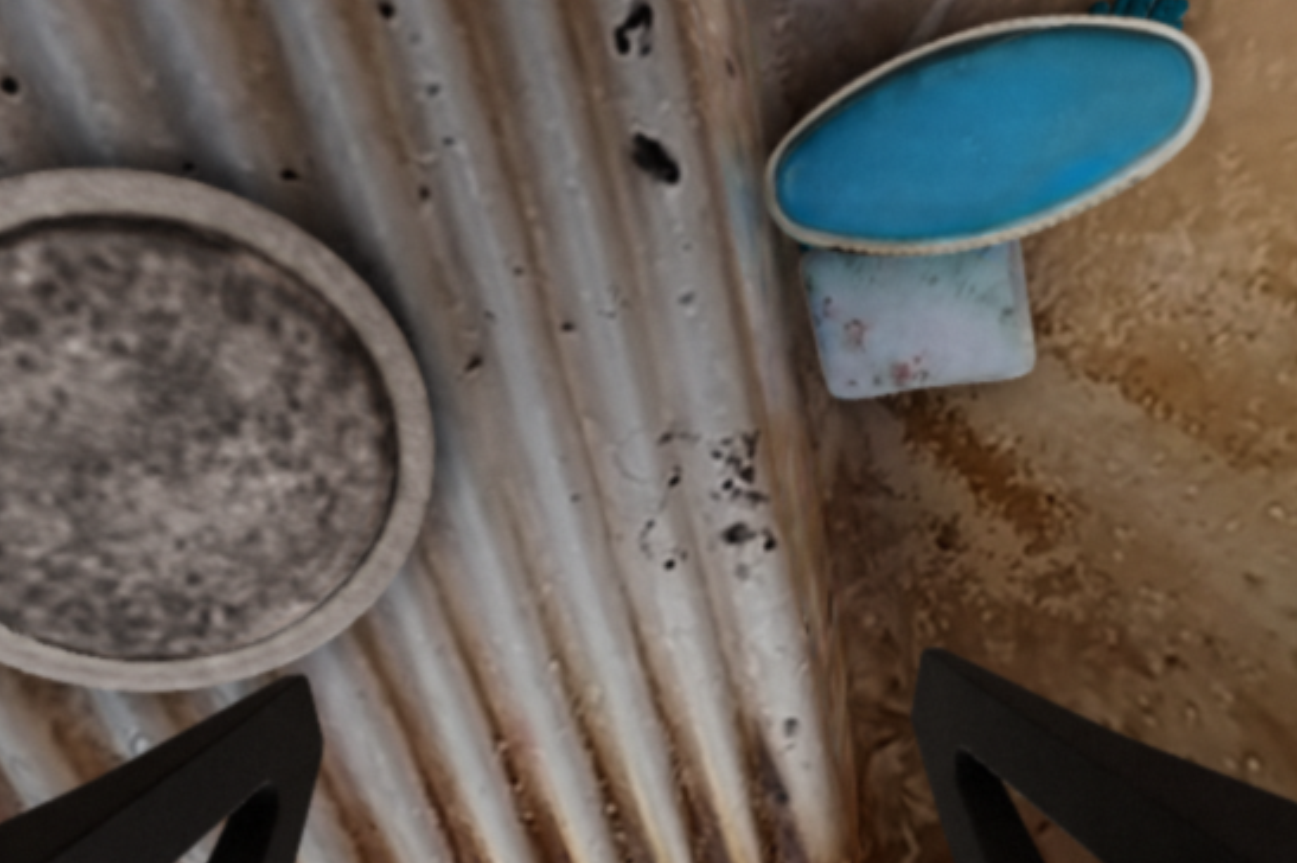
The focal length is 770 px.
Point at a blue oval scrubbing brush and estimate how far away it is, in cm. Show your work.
Pixel: (904, 136)
Endpoints: (955, 35), (1019, 236)
Span in the image = √((1019 − 955)² + (236 − 35)²) = 211 px
Real span ≈ 6.4 cm
Depth = focal length × real span ÷ span in the image = 770 × 6.4 ÷ 211 = 23.4 cm
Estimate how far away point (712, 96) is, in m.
0.18
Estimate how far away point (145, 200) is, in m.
0.13
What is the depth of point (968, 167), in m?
0.24
